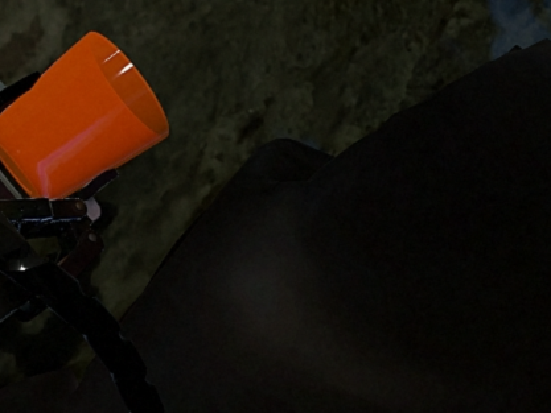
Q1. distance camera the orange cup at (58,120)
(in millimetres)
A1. 604 mm.

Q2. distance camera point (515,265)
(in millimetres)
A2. 615 mm.

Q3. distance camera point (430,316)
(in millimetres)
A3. 609 mm.

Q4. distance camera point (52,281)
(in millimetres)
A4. 313 mm.

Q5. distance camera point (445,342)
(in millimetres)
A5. 581 mm.

